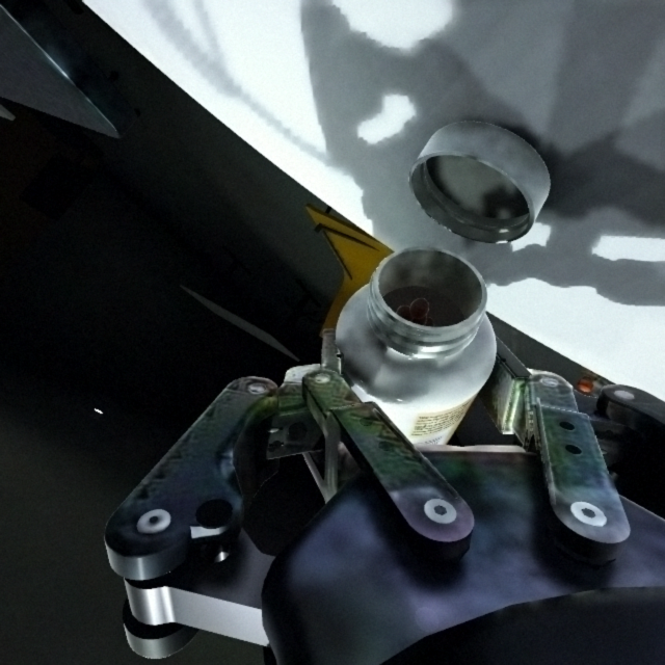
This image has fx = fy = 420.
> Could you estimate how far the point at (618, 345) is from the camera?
Approximately 0.179 meters.
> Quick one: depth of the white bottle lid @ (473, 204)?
The white bottle lid @ (473, 204) sits about 0.143 meters away.
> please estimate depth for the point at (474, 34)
I'd say 0.095 meters.
